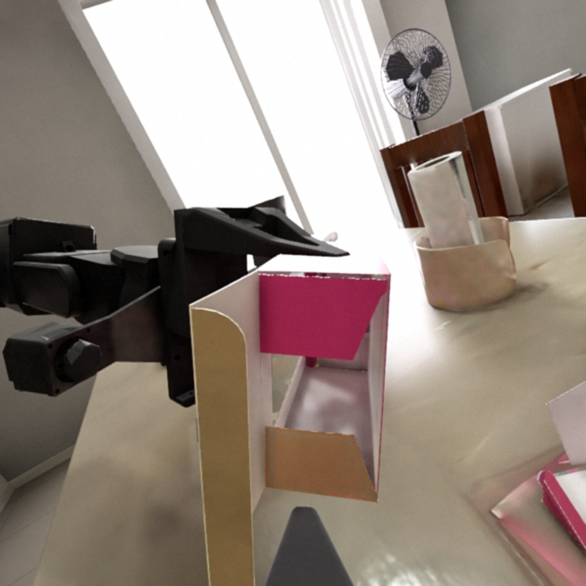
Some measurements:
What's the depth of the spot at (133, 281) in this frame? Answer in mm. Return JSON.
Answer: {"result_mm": 230}
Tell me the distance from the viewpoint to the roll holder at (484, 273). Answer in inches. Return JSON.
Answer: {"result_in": 18.7}
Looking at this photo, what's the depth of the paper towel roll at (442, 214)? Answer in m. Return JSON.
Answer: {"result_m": 0.492}
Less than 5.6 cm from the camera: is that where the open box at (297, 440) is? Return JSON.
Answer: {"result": false}
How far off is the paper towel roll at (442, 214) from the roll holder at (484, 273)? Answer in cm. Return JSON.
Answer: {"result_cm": 9.8}
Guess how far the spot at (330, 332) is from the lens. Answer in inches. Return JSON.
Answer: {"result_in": 5.0}
